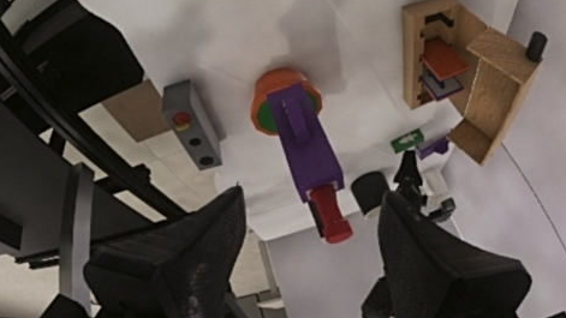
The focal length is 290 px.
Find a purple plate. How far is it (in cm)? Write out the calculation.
Pixel: (301, 137)
Opposite edges: (283, 149), (325, 133)
Apparent size = √((325 − 283)² + (149 − 133)²) = 45 px
Real size ≈ 3.5 cm
Distance = focal length × real size / apparent size = 290 × 3.5 / 45 = 22.6 cm
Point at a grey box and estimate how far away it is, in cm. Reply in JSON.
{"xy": [201, 149], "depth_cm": 36.2}
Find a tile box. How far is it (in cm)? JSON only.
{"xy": [511, 63], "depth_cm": 24.4}
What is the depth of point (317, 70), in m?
0.38
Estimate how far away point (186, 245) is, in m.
0.07
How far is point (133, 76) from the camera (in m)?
0.60
